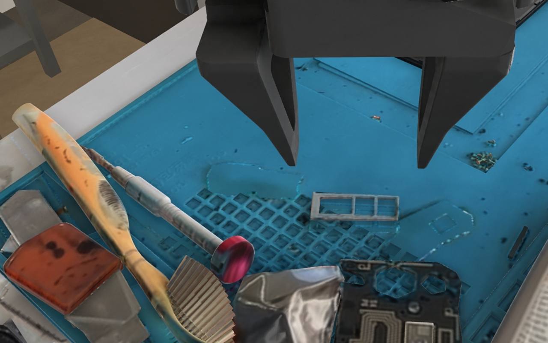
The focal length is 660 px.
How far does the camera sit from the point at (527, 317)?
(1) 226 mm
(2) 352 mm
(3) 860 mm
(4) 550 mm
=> 1
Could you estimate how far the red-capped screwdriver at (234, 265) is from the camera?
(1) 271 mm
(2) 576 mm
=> 1
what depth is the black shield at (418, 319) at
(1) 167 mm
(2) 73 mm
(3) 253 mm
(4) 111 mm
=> 3
